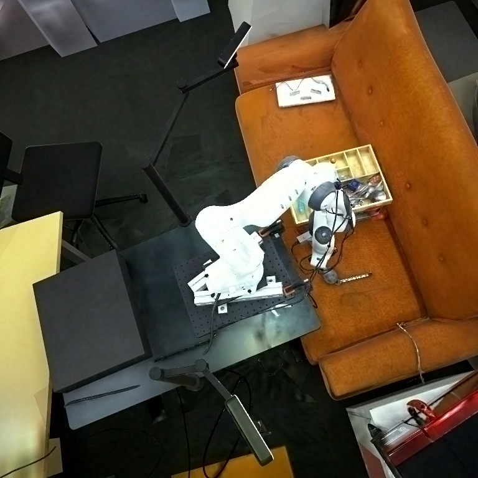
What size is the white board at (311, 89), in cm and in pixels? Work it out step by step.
Physical size: about 30.6 cm
Endpoints: (277, 94), (333, 86)
Size in the image = sqrt((333 - 277)^2 + (94 - 86)^2) = 57 px
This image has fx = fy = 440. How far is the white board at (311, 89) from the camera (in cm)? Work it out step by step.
Distance from the camera = focal length * physical size / size in the image = 440 * 30.6 / 57 = 236.2 cm
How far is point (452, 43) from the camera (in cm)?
247.9
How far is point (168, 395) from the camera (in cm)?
239.8
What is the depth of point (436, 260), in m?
1.815
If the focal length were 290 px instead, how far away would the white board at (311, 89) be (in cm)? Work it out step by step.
Distance from the camera = focal length * physical size / size in the image = 290 * 30.6 / 57 = 155.7 cm
